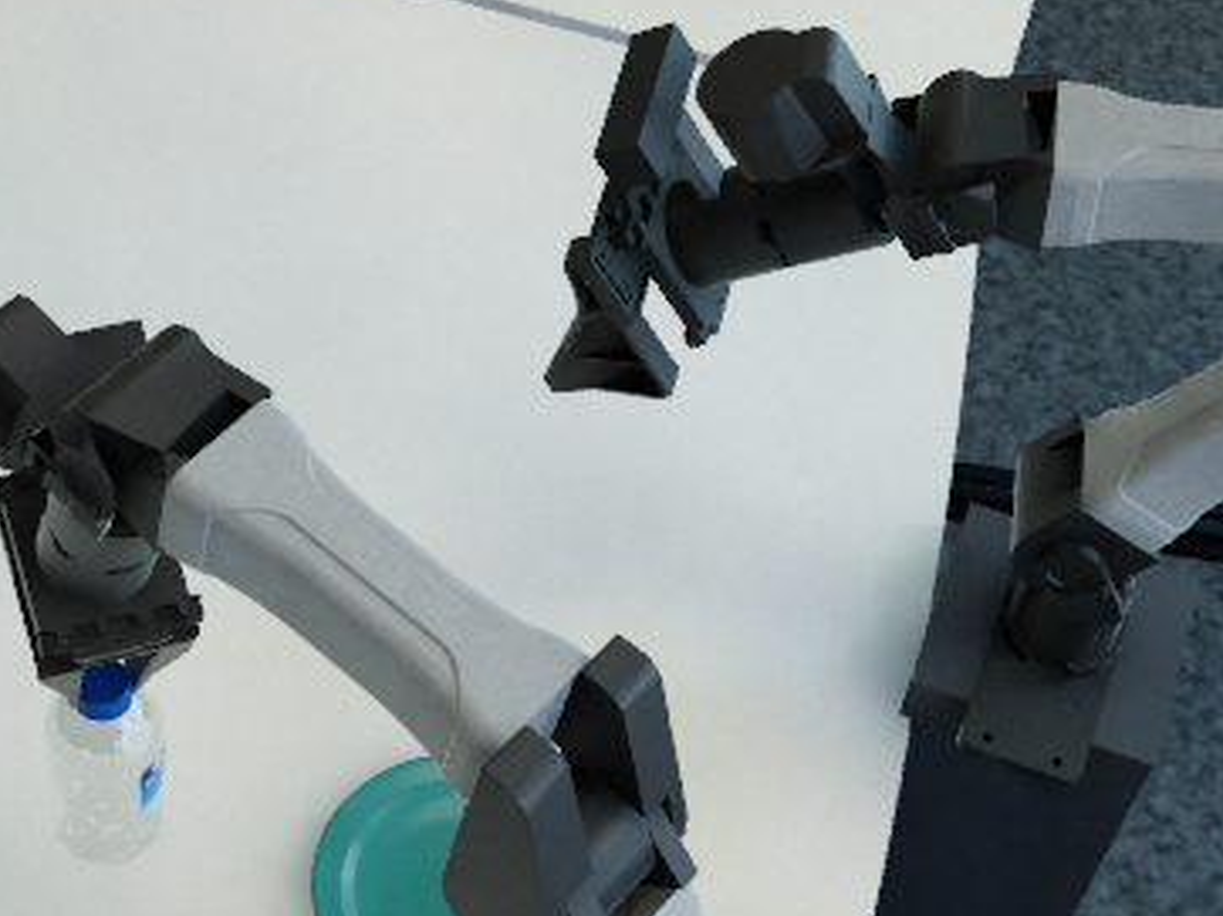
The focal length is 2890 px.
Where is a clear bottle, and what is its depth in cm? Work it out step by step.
Pixel: (126, 796)
Edges: (50, 782), (165, 773)
Size in the image = √((165 - 50)² + (782 - 773)²) = 115 px
Real size ≈ 5.9 cm
Distance from the camera = focal length · real size / size in the image = 2890 · 5.9 / 115 = 148.3 cm
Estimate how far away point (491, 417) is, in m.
1.78
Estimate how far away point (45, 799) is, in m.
1.59
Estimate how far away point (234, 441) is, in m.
1.20
